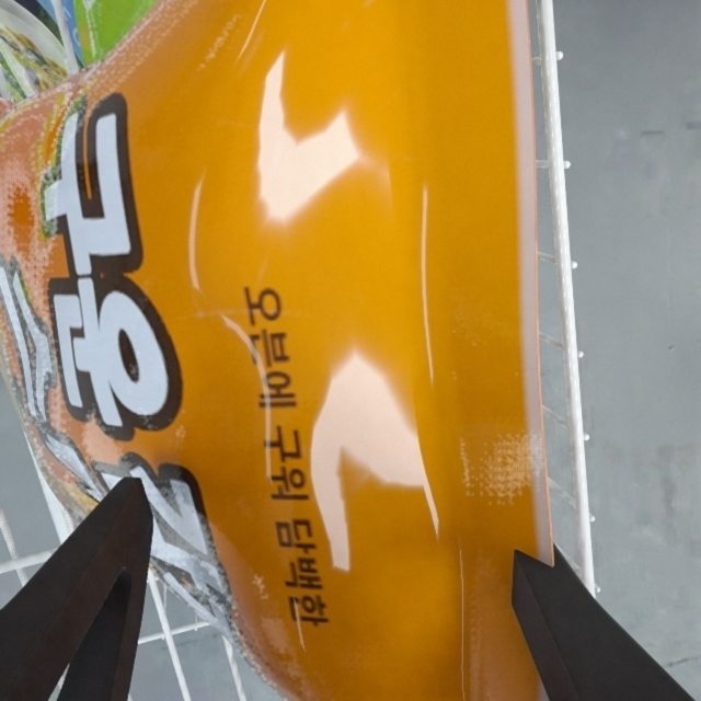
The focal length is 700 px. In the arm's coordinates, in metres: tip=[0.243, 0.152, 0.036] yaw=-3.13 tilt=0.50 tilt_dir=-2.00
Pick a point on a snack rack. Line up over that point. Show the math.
Snack rack: at (554, 157)
Where the gripper would land: (262, 362)
Error right in the picture ~ 0.074 m
Error up in the picture ~ 0.057 m
Picture right, in the arm's axes = (cos(yaw), sin(yaw)) = (cos(-3.13), sin(-3.13)) = (-1.000, -0.012)
Picture up, in the arm's axes = (-sin(yaw), cos(yaw)) = (0.012, -1.000)
Move = error right * picture right + error up * picture up = 0.074 * (-1.000, -0.012) + 0.057 * (0.012, -1.000) = (-0.073, -0.058) m
New position = tip + move = (0.243, 0.152) + (-0.073, -0.058) = (0.170, 0.094) m
Distance to move = sqrt((-0.073)**2 + (-0.058)**2) = 0.093 m
Lined up to begin with (within 0.02 m)? 0.093 >= 0.02, so no
